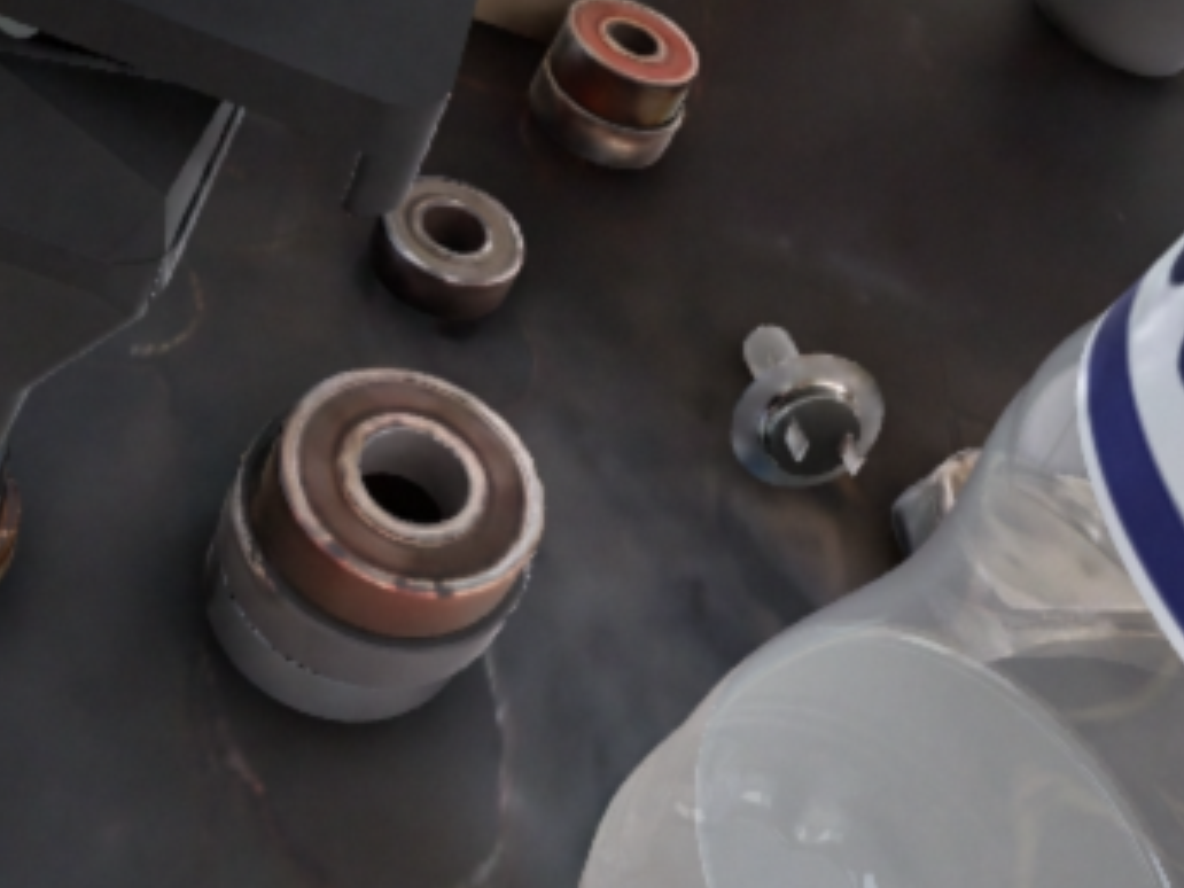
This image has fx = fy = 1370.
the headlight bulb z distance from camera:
297 millimetres
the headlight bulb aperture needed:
33 millimetres
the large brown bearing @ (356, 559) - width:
44 millimetres
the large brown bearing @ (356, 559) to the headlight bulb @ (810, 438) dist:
127 millimetres
